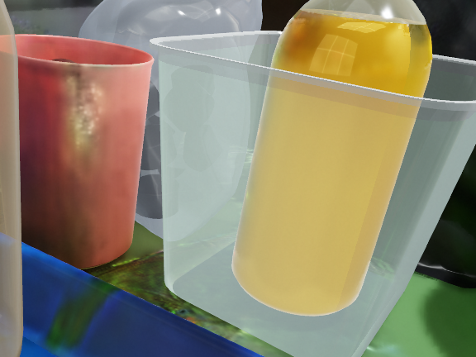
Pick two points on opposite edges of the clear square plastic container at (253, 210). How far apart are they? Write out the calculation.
Real size: about 11.0 cm
Edge pixels: (161, 175), (440, 217)
Apparent size = sqrt((440 - 161)^2 + (217 - 175)^2) = 282 px
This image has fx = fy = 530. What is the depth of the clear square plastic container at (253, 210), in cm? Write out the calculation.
Depth = focal length * real size / apparent size = 530 * 11.0 / 282 = 20.7 cm
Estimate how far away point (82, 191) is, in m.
0.24
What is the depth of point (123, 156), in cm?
24.9
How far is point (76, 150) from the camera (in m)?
0.23
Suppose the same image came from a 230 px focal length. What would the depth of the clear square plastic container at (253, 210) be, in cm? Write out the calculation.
Depth = focal length * real size / apparent size = 230 * 11.0 / 282 = 9.0 cm
